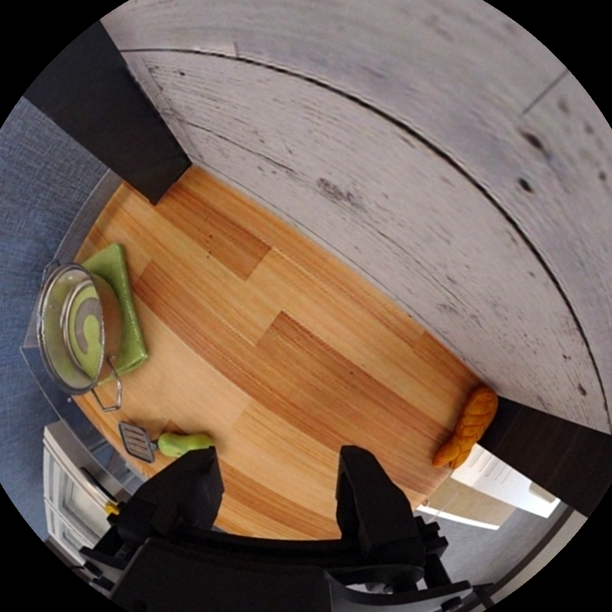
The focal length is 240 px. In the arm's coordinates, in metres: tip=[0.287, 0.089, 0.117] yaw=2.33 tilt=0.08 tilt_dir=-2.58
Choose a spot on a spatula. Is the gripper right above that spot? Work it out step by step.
Spatula: pixel (192, 441)
Spot straight below the gripper: (287, 412)
Error right in the image ≈ -0.067 m
Error up in the image ≈ -0.021 m
Image right, in the arm's axes = (cos(yaw), sin(yaw)) = (cos(2.33), sin(2.33)) = (-0.688, 0.725)
Image up, in the arm's axes = (-sin(yaw), cos(yaw)) = (-0.725, -0.688)
Move = error right · image right + error up · image up = -0.067 · (-0.688, 0.725) + (-0.021) · (-0.725, -0.688) = (0.061, -0.034) m
New position = tip + move = (0.287, 0.089) + (0.061, -0.034) = (0.348, 0.055) m
Distance to move = √(0.061² + (-0.034)²) = 0.070 m
Lined up (within 0.02 m)? 0.070 ≥ 0.02, so no
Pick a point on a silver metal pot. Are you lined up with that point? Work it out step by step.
Silver metal pot: pixel (76, 281)
Spot straight below the gripper: (287, 412)
Error right in the image ≈ -0.186 m
Error up in the image ≈ 0.094 m
Image right, in the arm's axes = (cos(yaw), sin(yaw)) = (cos(2.33), sin(2.33)) = (-0.688, 0.725)
Image up, in the arm's axes = (-sin(yaw), cos(yaw)) = (-0.725, -0.688)
Move = error right · image right + error up · image up = -0.186 · (-0.688, 0.725) + 0.094 · (-0.725, -0.688) = (0.060, -0.200) m
New position = tip + move = (0.287, 0.089) + (0.060, -0.200) = (0.347, -0.111) m
Distance to move = √(0.060² + (-0.200)²) = 0.209 m
Lined up (within 0.02 m)? 0.209 ≥ 0.02, so no
